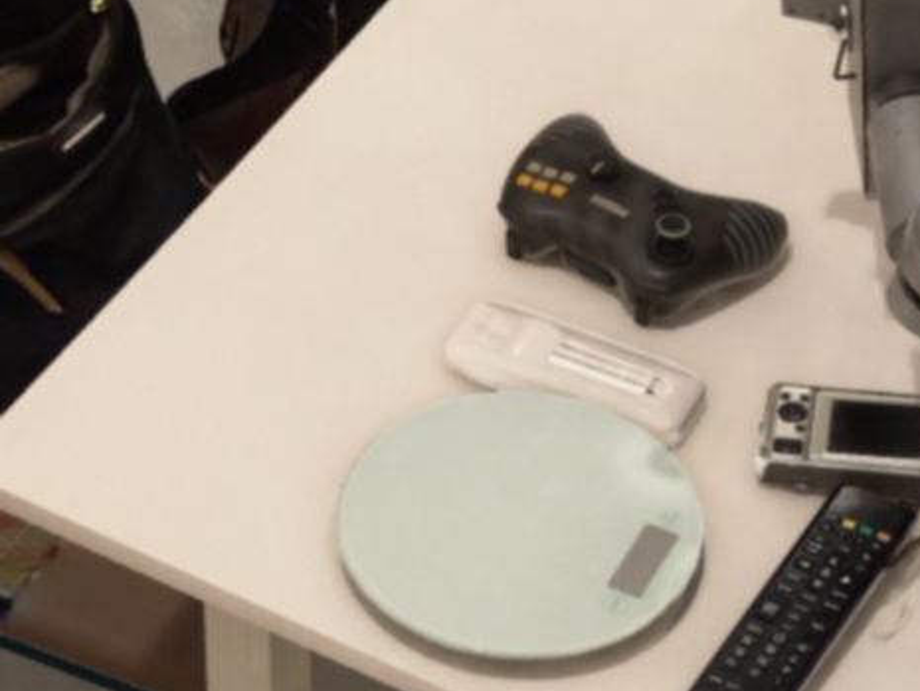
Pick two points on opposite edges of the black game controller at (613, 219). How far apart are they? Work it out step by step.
Physical size ≈ 13.9 cm
Edge pixels: (510, 168), (735, 280)
Size in the image = sqrt((735 - 510)^2 + (280 - 168)^2) = 251 px
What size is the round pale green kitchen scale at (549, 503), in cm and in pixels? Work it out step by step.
Physical size ≈ 18.8 cm
Edge pixels: (334, 525), (702, 525)
Size in the image = 702 - 334 = 368 px
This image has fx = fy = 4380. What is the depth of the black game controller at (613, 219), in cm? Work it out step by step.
Depth = focal length * physical size / size in the image = 4380 * 13.9 / 251 = 242.6 cm
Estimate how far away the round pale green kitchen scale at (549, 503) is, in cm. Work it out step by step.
Depth = focal length * physical size / size in the image = 4380 * 18.8 / 368 = 223.8 cm
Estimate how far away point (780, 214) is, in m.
2.406
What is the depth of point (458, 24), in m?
2.539
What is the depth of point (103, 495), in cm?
225.7
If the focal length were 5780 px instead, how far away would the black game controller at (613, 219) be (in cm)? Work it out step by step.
Depth = focal length * physical size / size in the image = 5780 * 13.9 / 251 = 320.1 cm
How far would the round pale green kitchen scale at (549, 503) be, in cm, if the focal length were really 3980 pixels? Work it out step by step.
Depth = focal length * physical size / size in the image = 3980 * 18.8 / 368 = 203.3 cm
